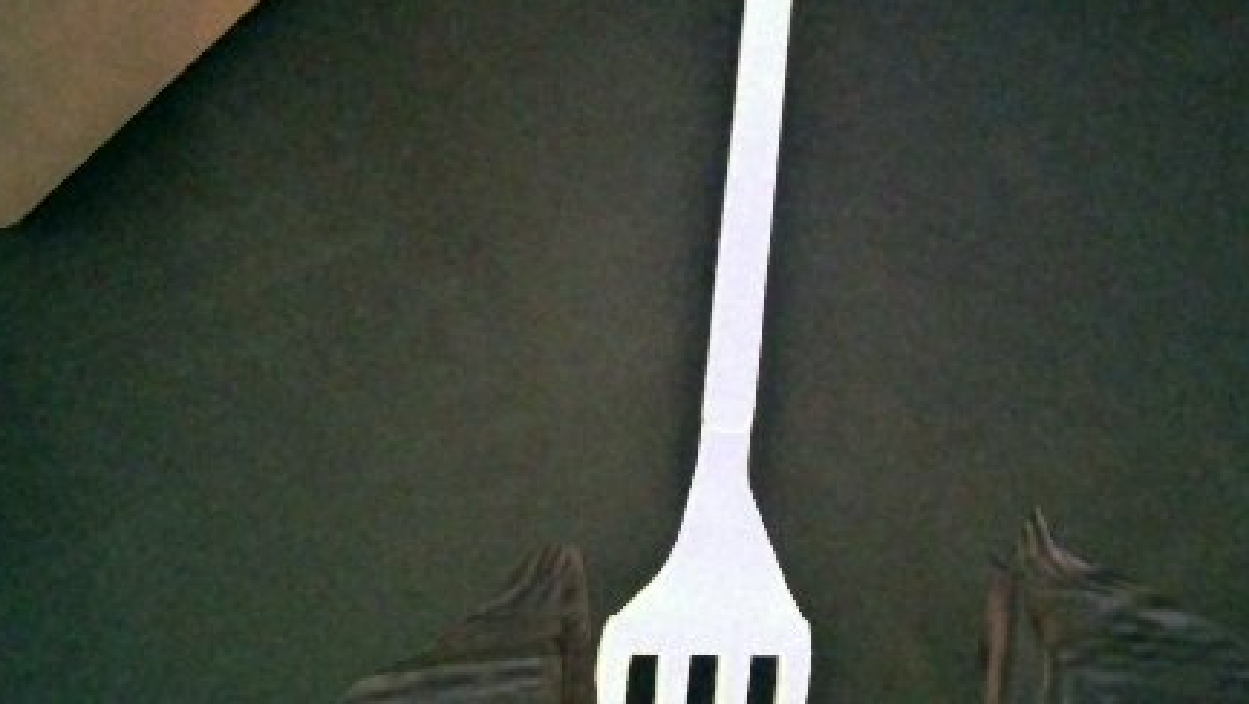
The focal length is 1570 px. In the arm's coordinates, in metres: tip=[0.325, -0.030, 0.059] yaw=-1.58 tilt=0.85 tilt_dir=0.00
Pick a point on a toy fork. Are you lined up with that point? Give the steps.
Toy fork: at (725, 564)
Spot straight below the gripper: (759, 650)
Error right in the image ≈ -0.003 m
Error up in the image ≈ 0.010 m
Image right, in the arm's axes = (cos(yaw), sin(yaw)) = (cos(-1.58), sin(-1.58)) = (-0.009, -1.000)
Image up, in the arm's axes = (-sin(yaw), cos(yaw)) = (1.000, -0.009)
Move = error right × image right + error up × image up = -0.003 × (-0.009, -1.000) + 0.010 × (1.000, -0.009) = (0.010, 0.003) m
Target = tip + move = (0.325, -0.030) + (0.010, 0.003) = (0.335, -0.027) m
Length of the move = √(0.010² + 0.003²) = 0.010 m
Lined up (within 0.02 m)? 0.010 < 0.02, so yes
